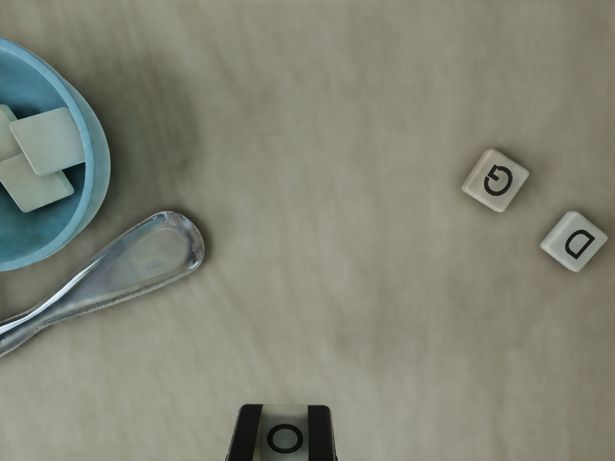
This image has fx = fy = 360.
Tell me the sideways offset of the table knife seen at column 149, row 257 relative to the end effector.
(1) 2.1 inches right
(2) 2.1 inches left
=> (2) 2.1 inches left
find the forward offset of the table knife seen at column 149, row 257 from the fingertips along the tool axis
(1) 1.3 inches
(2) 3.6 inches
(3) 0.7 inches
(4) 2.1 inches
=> (1) 1.3 inches
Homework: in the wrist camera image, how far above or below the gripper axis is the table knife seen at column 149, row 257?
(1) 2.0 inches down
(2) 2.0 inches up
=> (2) 2.0 inches up
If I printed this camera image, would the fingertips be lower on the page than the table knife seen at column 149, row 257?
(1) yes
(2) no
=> (1) yes
